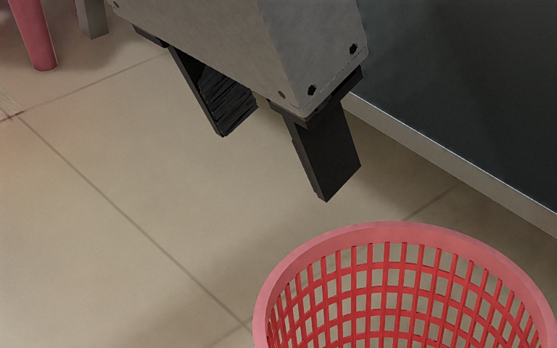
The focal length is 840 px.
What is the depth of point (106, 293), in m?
1.062
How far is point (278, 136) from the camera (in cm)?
131.9
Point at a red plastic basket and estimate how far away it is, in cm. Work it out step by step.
Location: (277, 280)
Endpoints: (263, 284), (535, 284)
Apparent size = 535 - 263 = 272 px
Physical size ≈ 22.8 cm
Distance from the camera = focal length * physical size / apparent size = 840 * 22.8 / 272 = 70.4 cm
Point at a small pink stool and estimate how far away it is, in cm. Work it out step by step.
Location: (35, 28)
Endpoints: (22, 37), (48, 28)
Apparent size = sqrt((48 - 22)^2 + (37 - 28)^2) = 28 px
Physical size ≈ 4.7 cm
Distance from the camera = focal length * physical size / apparent size = 840 * 4.7 / 28 = 141.0 cm
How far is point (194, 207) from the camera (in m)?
1.189
